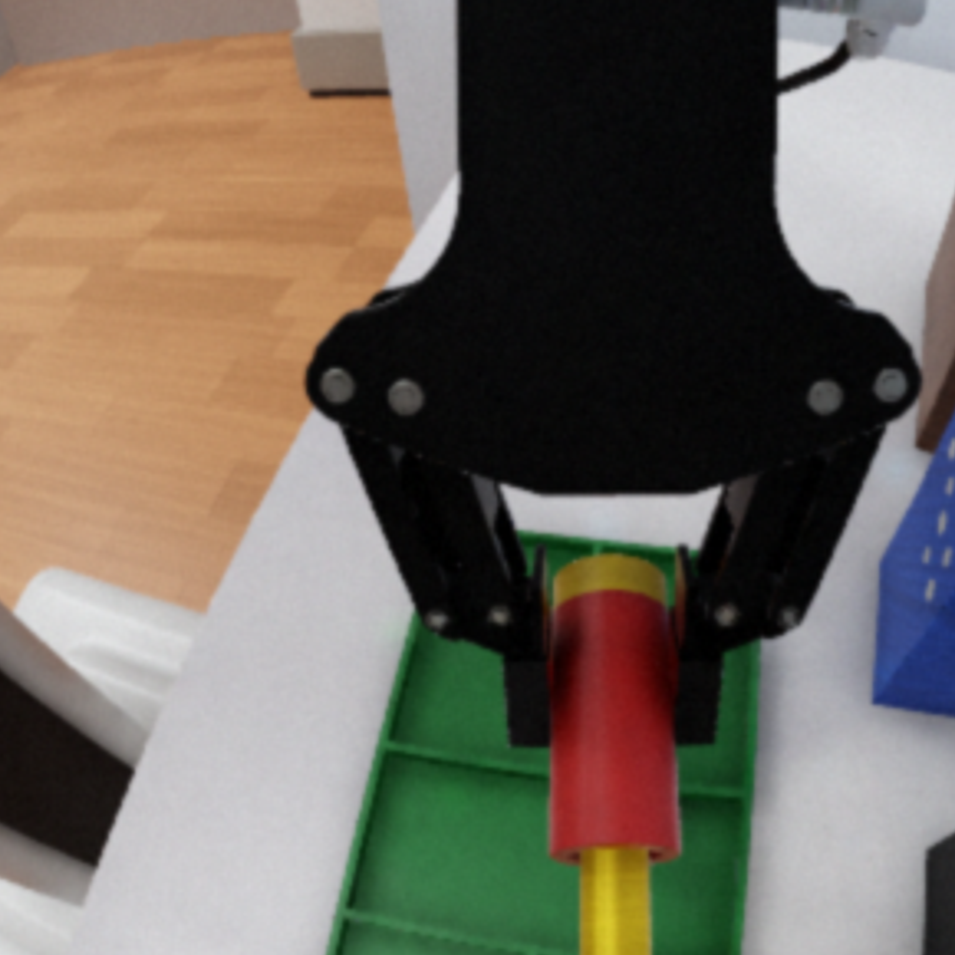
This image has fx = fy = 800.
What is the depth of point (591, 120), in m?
0.097
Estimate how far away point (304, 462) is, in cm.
29.4
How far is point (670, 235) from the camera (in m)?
0.103
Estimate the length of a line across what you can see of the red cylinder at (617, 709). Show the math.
Real span ≈ 2.1 cm
Edge pixels: (553, 709), (670, 709)
Span in pixels = 670 - 553 = 117 px
